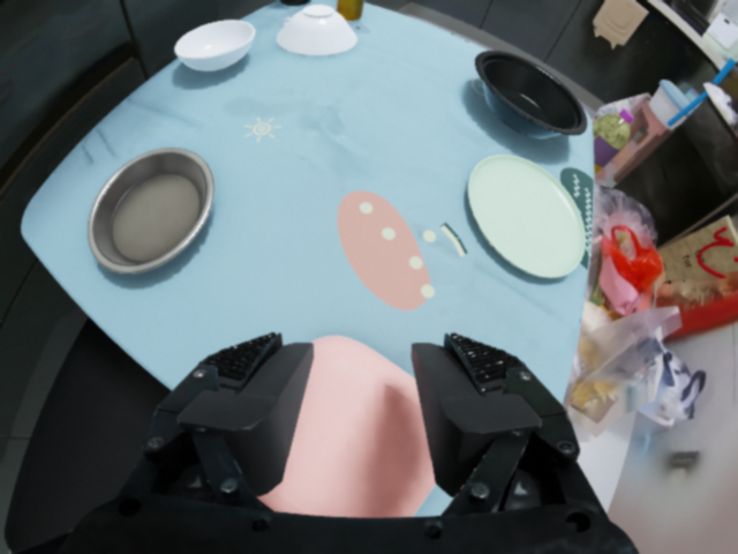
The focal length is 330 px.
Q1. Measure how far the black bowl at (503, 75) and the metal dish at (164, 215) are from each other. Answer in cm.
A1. ~43.5 centimetres

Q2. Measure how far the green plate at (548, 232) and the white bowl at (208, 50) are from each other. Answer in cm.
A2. ~45.4 centimetres

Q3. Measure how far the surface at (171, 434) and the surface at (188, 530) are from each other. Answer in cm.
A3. ~4.8 centimetres

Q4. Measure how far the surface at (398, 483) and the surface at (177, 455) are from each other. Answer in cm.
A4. ~14.1 centimetres

